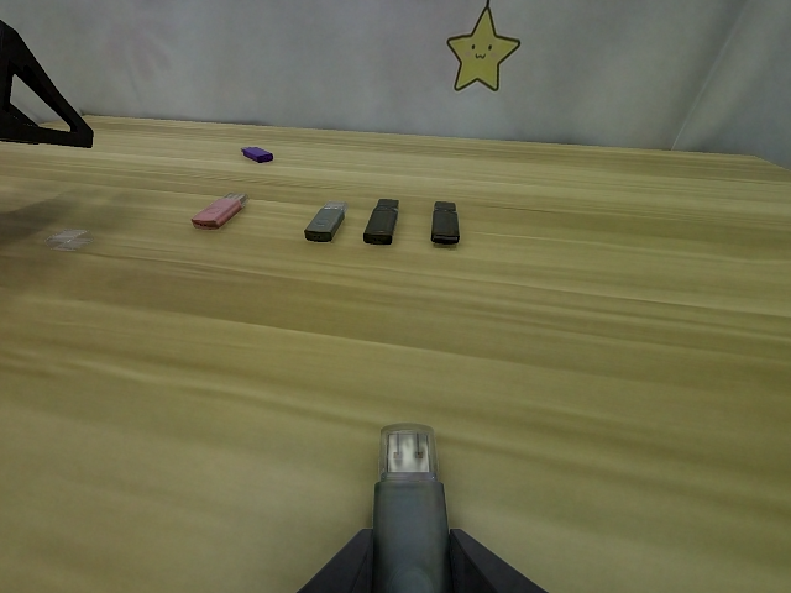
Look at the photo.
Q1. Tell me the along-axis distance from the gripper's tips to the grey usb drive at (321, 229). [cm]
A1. 13.0

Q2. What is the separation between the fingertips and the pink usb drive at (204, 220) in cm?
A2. 22.8

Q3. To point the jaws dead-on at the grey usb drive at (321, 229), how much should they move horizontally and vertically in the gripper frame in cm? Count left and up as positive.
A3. 5.2, 11.2

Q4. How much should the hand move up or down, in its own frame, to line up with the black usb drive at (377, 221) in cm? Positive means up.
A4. 11.9

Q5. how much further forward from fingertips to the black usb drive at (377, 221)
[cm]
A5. 14.0

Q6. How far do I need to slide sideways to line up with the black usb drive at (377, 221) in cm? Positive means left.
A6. 1.6

